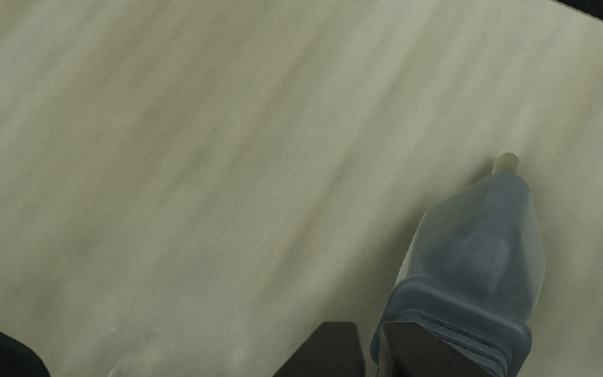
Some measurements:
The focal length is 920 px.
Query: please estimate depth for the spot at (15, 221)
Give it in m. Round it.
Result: 0.17 m
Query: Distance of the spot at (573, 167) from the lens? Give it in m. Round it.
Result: 0.19 m
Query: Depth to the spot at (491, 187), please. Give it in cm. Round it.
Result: 15 cm
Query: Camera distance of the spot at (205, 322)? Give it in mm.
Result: 164 mm
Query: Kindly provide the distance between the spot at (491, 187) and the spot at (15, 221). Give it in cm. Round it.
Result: 9 cm
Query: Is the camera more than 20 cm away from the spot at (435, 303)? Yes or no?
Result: no
